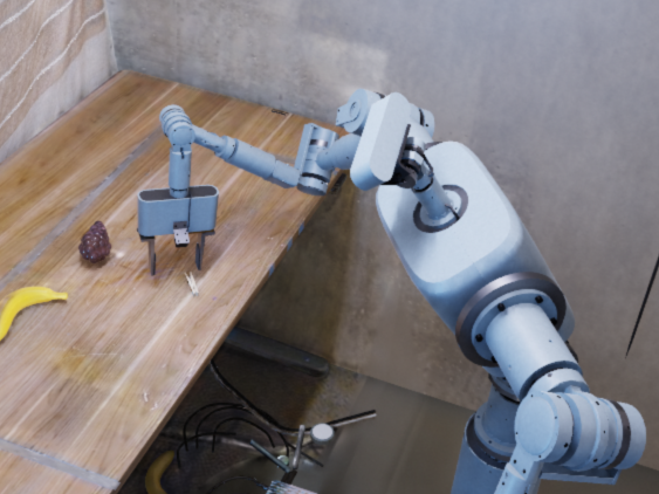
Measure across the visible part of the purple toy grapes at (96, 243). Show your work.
Physical size ≈ 7.9 cm
Endpoints: (83, 259), (107, 231)
Size in pixels = √((107 − 83)² + (259 − 231)²) = 37 px
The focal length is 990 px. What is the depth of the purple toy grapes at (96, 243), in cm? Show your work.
Depth = focal length × physical size ÷ size in pixels = 990 × 7.9 ÷ 37 = 211.4 cm
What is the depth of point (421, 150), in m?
1.426
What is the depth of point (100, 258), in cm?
208.8
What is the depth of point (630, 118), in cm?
243.9
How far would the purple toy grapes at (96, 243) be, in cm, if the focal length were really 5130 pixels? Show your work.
Depth = focal length × physical size ÷ size in pixels = 5130 × 7.9 ÷ 37 = 1095.3 cm
